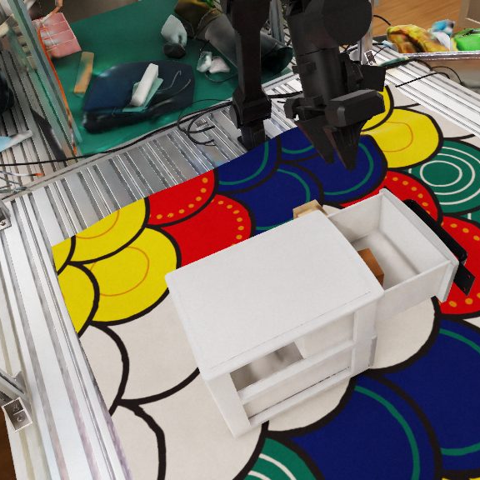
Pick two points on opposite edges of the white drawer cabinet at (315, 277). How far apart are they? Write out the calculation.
Actual size ≈ 25.0 cm
Endpoints: (286, 222), (363, 370)
Size in pixels = √((363 − 286)² + (370 − 222)²) = 167 px
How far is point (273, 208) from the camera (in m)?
0.93
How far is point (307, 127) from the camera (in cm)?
63.4
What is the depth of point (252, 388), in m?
0.57
